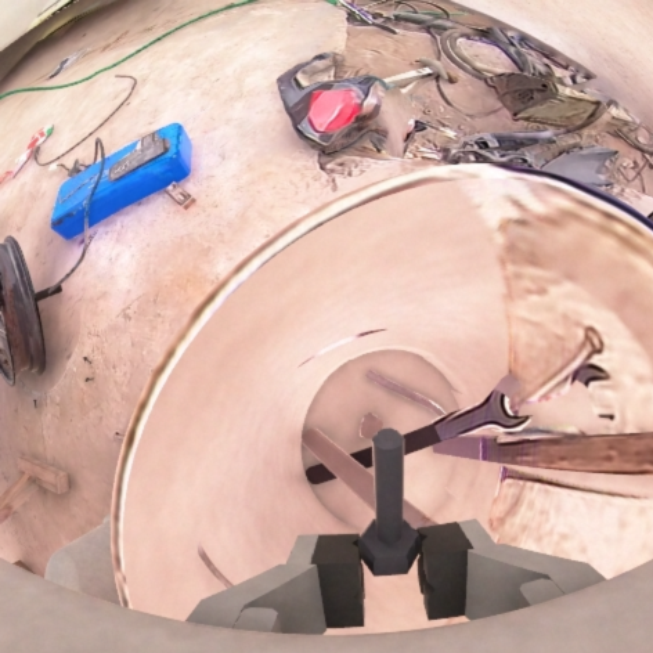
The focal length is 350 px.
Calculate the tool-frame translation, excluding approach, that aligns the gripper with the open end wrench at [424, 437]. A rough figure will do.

5cm to the right, 2cm down

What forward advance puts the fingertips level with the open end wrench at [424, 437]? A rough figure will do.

26cm

